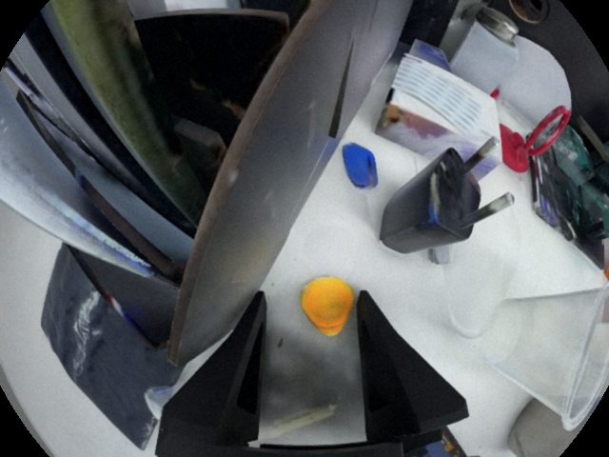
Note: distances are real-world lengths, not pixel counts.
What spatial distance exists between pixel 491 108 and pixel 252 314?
0.21m

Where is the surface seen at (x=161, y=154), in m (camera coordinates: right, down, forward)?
(-0.025, -0.013, 0.035)

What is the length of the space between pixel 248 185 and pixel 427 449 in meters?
0.19

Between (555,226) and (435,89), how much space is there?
169 millimetres

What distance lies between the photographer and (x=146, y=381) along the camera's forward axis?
4.12 inches

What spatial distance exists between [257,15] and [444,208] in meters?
0.08

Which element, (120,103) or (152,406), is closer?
(120,103)

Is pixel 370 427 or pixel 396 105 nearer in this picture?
pixel 370 427

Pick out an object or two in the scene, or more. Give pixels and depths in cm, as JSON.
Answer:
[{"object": "olive curved panel", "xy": [120, 89], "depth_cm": 2.0}, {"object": "yellow pry pick", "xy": [327, 311], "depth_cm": 12.1}, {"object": "dark curved strip", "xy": [99, 133], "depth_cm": 2.5}, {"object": "clear plastic cup", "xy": [535, 353], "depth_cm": 6.1}, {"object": "black plug", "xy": [419, 222], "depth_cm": 8.7}]

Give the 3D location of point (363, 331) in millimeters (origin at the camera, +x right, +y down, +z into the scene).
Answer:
(30, 51, 107)

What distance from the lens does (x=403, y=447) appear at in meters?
0.05

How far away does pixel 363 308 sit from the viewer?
0.355 ft

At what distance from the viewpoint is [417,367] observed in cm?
6.4

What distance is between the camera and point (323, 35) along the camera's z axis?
0.04 metres

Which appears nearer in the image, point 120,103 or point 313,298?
point 120,103

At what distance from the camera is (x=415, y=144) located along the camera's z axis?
142 millimetres

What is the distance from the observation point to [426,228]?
0.08m

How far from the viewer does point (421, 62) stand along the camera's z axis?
133 millimetres
